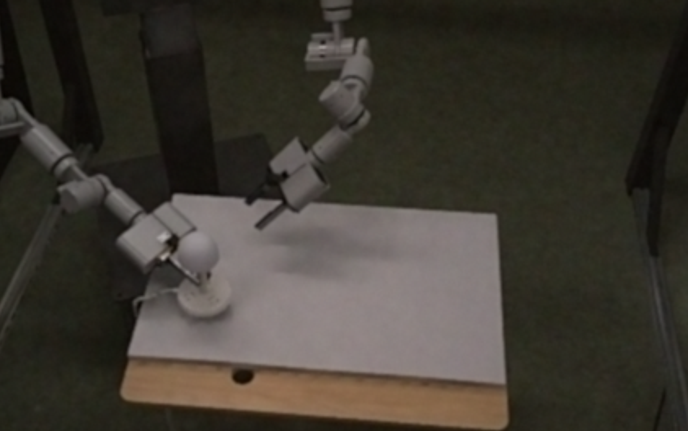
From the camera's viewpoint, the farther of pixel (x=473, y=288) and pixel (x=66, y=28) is pixel (x=66, y=28).
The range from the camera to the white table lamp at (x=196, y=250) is 1.81 metres.
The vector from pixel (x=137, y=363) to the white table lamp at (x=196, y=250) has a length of 0.30 metres.
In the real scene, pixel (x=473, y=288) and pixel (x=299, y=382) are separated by 0.46 metres, point to point.
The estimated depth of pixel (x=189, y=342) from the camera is 1.90 metres.
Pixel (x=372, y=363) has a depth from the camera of 1.87 metres.
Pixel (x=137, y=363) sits 1.89 metres from the camera.
